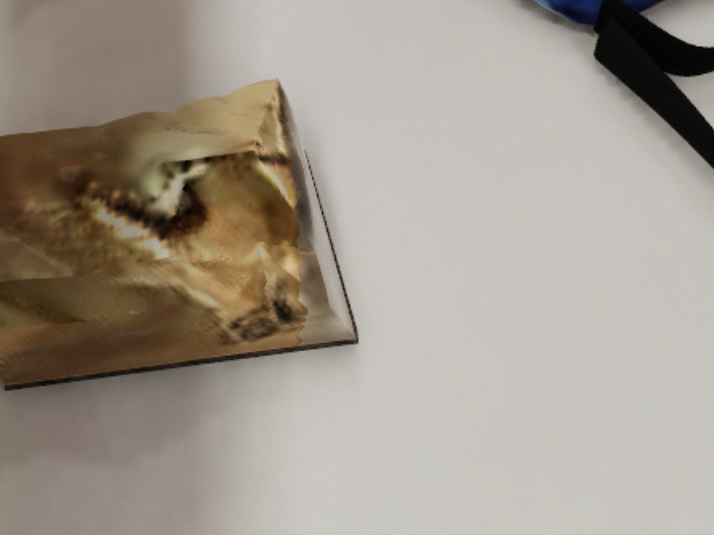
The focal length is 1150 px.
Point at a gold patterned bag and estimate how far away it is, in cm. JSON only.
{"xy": [141, 244], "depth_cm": 41.2}
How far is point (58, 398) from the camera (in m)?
0.452
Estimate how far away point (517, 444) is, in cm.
44.5
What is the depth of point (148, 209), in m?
0.414
